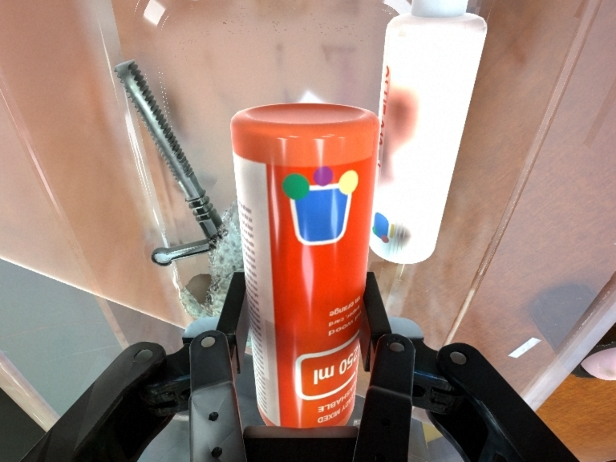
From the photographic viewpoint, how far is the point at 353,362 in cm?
14.9

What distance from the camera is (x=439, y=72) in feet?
0.54

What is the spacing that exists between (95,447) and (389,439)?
73mm

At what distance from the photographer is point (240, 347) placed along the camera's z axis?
130mm

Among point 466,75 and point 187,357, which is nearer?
point 187,357

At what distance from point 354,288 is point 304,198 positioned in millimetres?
43

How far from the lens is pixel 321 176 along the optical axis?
101 millimetres

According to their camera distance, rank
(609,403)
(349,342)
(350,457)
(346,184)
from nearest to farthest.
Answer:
(350,457)
(346,184)
(349,342)
(609,403)

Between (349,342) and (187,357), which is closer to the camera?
(187,357)

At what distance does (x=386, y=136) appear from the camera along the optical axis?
0.20 meters

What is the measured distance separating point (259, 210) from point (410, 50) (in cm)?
11.2

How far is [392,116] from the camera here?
0.19 m

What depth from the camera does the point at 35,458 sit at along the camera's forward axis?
8.2 cm

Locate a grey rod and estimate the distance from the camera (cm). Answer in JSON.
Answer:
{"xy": [206, 210], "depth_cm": 25.4}

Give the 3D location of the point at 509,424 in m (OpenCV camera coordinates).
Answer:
(0.051, 0.049, 0.089)

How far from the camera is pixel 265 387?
0.15 metres

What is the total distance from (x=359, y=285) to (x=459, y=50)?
0.12m

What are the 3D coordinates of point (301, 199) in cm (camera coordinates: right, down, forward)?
(-0.2, -0.9, 10.4)

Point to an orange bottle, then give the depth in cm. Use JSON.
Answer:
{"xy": [314, 184], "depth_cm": 10.2}
